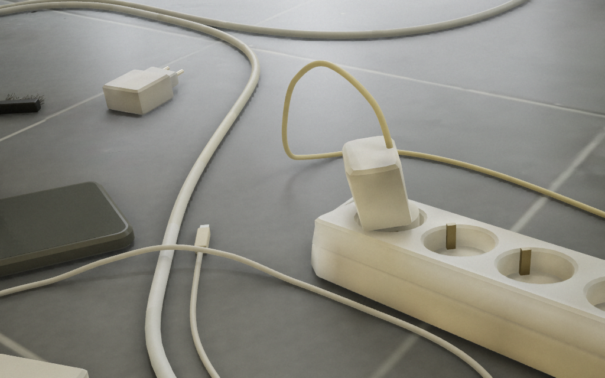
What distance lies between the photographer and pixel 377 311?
436 millimetres

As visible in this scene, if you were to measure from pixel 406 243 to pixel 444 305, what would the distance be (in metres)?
0.039

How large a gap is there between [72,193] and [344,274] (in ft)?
0.736

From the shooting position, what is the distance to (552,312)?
1.225 feet

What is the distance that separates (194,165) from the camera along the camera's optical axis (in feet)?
1.967

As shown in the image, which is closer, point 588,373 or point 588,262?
point 588,373

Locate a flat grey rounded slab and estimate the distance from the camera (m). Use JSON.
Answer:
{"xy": [78, 227], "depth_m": 0.526}

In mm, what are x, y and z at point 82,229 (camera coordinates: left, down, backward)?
(146, 27, -523)

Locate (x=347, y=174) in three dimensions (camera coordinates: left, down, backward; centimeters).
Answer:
(-2.4, -0.8, -42.5)

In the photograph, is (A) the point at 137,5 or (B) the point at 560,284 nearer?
(B) the point at 560,284

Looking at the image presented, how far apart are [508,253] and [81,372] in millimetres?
227

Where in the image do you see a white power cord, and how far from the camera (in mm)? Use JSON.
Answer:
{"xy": [133, 7], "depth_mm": 1019}

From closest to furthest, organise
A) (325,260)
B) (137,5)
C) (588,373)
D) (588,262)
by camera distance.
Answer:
(588,373)
(588,262)
(325,260)
(137,5)

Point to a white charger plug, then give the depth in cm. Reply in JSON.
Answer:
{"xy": [143, 87], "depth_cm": 70.9}

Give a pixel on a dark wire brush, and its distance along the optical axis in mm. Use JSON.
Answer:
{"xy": [9, 104], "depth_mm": 739}

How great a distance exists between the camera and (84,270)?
0.489 m

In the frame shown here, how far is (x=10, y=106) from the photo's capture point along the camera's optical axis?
0.740 meters

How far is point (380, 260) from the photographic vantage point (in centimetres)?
43.6

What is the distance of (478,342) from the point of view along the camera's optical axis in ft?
1.342

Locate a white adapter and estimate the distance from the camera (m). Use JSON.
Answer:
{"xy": [387, 189], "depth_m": 0.424}

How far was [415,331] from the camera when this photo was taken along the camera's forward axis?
0.421m

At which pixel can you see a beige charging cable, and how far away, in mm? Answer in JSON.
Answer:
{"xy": [361, 90], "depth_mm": 439}

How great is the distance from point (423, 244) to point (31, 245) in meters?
0.255
